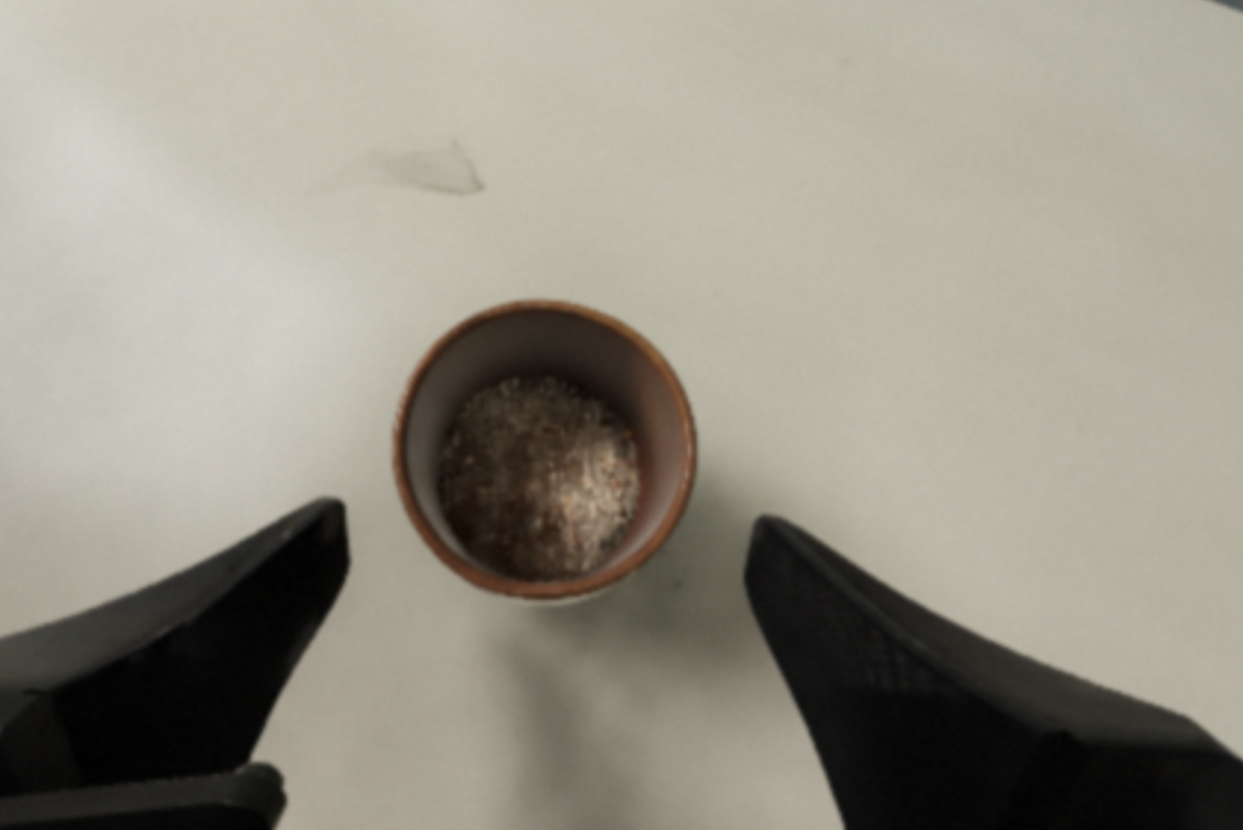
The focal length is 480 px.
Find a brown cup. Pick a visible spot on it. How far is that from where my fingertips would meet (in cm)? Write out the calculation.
Where the fingertips would meet: pixel (551, 542), depth ≈ 12.0 cm
Brown cup: pixel (559, 494), depth ≈ 14.3 cm
Forward = object depth - fingertip depth = 14.3 - 12.0 = 2.3 cm
Right of the fingertips ≈ 0.2 cm
Down from the fingertips ≈ -0.6 cm
Straight-line distance = sqrt(forward^2 + right^2 + down^2) = sqrt(2.3^2 + 0.2^2 + (-0.6)^2) = 2.4 cm
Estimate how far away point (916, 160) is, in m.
0.242
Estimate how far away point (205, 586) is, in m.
0.077
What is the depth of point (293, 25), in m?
0.240
